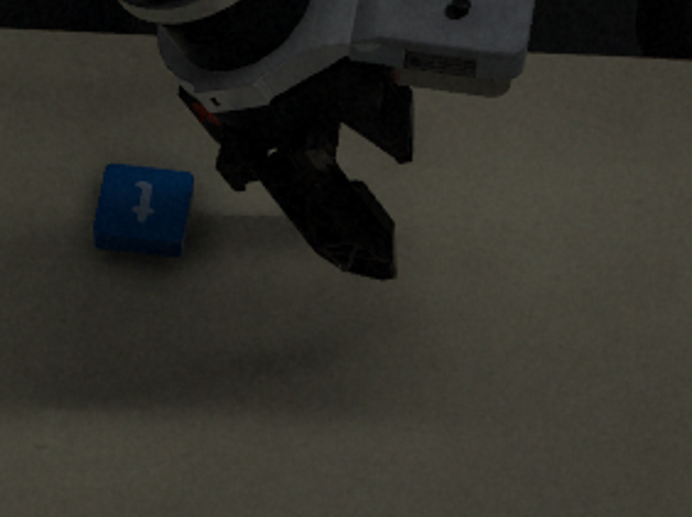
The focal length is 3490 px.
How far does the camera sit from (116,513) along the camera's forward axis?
3.853 ft

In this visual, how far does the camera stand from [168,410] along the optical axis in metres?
1.199

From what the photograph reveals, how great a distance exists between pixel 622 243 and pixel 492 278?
1.93 inches

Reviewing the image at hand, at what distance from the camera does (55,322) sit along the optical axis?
122.0cm

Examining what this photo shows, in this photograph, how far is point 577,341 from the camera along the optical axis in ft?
4.006

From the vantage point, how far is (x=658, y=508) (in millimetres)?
1182

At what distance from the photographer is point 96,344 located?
3.985ft

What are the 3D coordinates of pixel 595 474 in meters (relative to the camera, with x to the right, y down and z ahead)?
(0.084, 0.073, 1.189)

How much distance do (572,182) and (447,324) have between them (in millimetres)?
78

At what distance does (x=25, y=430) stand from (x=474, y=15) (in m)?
0.225

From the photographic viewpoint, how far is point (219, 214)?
4.098 ft

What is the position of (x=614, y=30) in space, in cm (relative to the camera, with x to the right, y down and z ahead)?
(17.6, -15.0, 230.6)

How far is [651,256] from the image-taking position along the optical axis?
1.243m

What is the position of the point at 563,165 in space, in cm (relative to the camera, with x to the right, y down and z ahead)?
(7.8, -3.4, 126.6)

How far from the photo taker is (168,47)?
1125 mm
